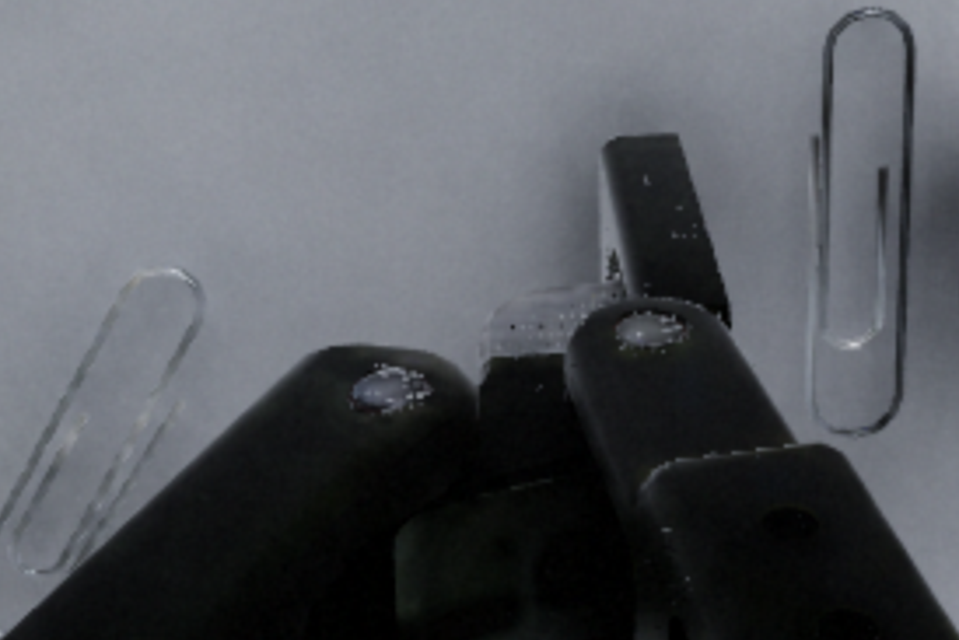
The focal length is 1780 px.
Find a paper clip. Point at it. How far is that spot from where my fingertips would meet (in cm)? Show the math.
Where the fingertips would meet: at (818, 216), depth ≈ 17.2 cm
Paper clip: at (820, 197), depth ≈ 17.8 cm
Forward = object depth − fingertip depth = 17.8 − 17.2 = 0.6 cm
Right of the fingertips ≈ 0.1 cm
Down from the fingertips ≈ -0.1 cm
Distance = √(forward² + right² + down²) = √(0.6² + 0.1² + (-0.1)²) = 0.6 cm
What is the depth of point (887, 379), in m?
0.188
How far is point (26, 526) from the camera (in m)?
0.187
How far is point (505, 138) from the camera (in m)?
0.177
